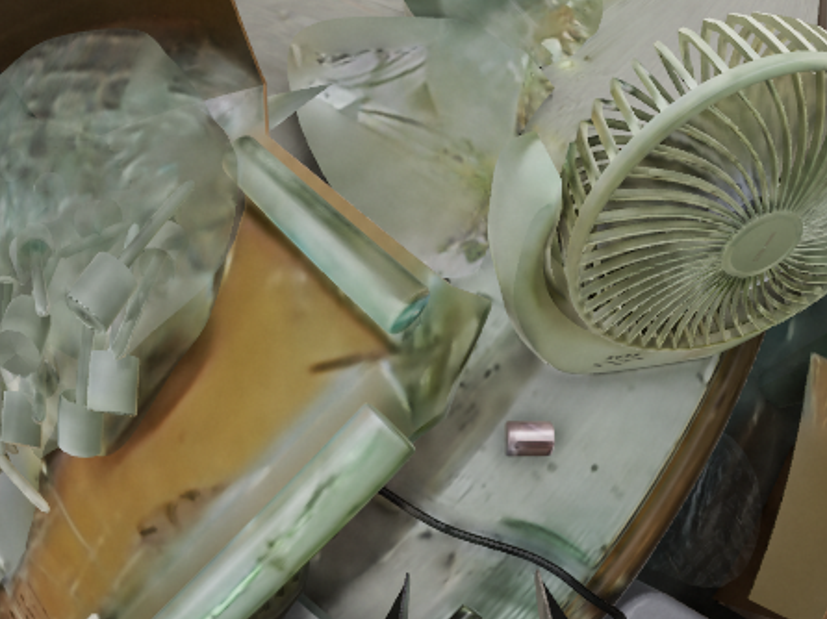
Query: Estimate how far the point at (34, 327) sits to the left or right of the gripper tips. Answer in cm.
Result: left: 14.4
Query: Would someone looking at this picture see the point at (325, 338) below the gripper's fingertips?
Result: no
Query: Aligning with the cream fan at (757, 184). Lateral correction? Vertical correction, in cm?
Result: right: 11.1, up: 10.5
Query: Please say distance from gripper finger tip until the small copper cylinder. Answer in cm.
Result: 12.8
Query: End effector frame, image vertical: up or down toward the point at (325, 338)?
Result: up
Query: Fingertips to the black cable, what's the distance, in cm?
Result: 12.3
